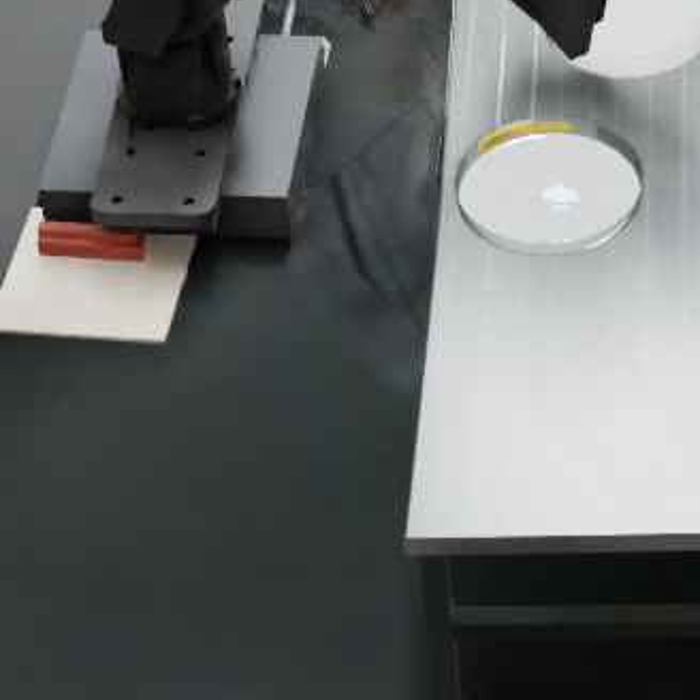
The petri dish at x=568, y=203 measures 0.10 m across.
